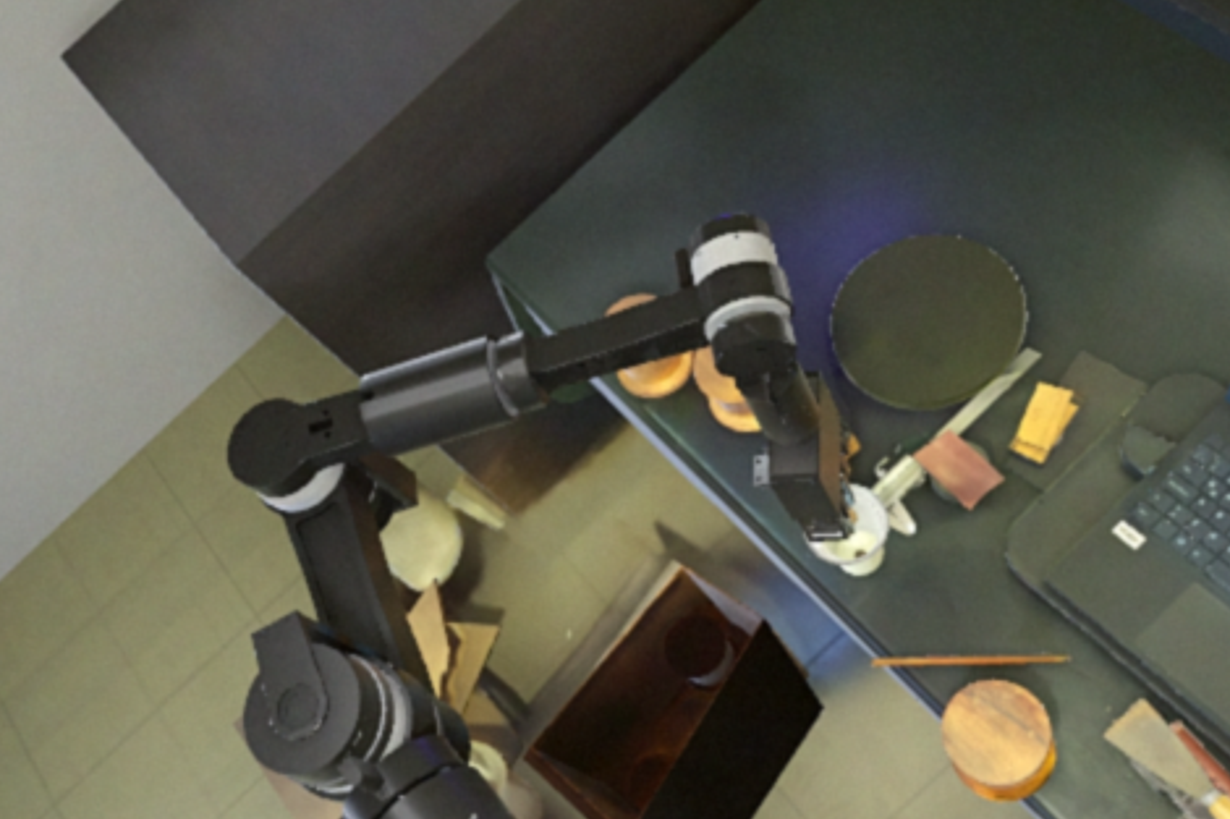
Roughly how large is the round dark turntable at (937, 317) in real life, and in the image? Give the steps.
Real size ≈ 19.5 cm
Edges: (834, 352), (1022, 290)
Size in the image = sqrt((1022 - 834)^2 + (352 - 290)^2) = 198 px
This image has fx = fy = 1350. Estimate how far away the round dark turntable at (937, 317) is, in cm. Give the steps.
Depth = focal length * real size / size in the image = 1350 * 19.5 / 198 = 133.0 cm
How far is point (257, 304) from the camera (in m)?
2.633
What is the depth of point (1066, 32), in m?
1.472
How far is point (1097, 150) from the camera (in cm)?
140.6
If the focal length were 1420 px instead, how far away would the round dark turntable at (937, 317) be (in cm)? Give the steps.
Depth = focal length * real size / size in the image = 1420 * 19.5 / 198 = 139.8 cm
